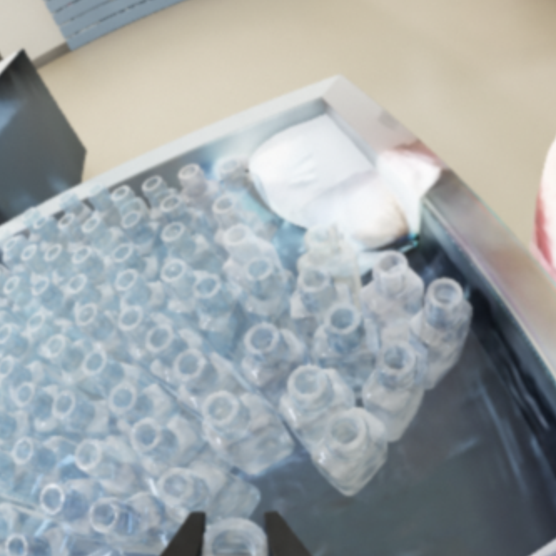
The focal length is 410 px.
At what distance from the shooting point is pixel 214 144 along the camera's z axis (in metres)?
0.387

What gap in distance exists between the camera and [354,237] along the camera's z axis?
0.298 m

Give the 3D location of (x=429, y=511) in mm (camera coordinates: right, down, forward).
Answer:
(87, 130, 196)

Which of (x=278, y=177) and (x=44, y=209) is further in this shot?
(x=44, y=209)

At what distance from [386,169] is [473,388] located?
0.559ft

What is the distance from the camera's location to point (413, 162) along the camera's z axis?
0.290 metres

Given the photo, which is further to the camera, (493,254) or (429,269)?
(429,269)

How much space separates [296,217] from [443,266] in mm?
125

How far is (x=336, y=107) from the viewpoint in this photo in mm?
363

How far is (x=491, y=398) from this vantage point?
0.224 m

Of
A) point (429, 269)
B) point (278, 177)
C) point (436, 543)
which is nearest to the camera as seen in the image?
point (436, 543)

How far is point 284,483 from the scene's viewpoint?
22.7cm

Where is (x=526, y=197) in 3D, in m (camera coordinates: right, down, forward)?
(0.820, -0.236, 1.169)

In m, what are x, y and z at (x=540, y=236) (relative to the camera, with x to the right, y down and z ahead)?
(0.278, -0.036, 0.375)

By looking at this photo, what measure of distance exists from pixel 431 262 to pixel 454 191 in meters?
0.055

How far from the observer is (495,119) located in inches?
56.19

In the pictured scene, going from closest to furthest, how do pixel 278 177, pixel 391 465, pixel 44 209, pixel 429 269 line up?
pixel 391 465 → pixel 429 269 → pixel 278 177 → pixel 44 209

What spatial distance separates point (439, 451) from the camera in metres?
0.215

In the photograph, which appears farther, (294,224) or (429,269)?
(294,224)

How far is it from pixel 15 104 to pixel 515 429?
1.630 m

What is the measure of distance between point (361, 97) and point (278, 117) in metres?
0.085

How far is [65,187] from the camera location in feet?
4.758

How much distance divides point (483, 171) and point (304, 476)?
4.447 feet
